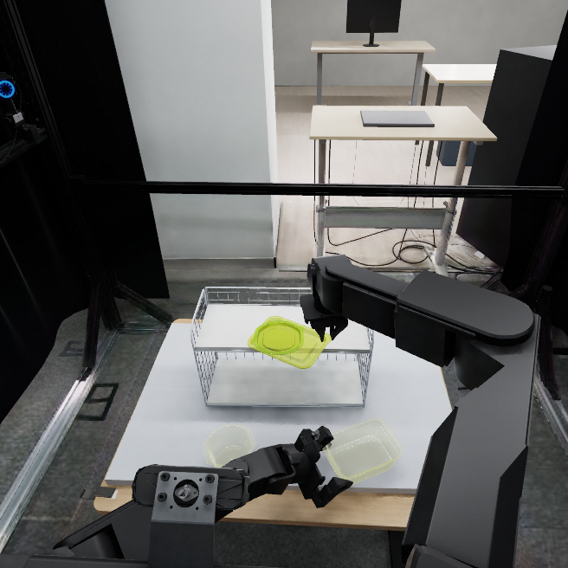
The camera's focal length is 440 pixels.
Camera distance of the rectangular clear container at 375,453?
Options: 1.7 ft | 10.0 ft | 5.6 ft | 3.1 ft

3.1 ft

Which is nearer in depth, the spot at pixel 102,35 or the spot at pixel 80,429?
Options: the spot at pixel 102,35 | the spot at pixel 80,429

the spot at pixel 102,35

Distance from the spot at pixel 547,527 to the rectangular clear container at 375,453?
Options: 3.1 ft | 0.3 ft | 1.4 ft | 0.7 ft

3.1 ft

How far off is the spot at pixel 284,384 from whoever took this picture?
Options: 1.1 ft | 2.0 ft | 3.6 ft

3.6 ft

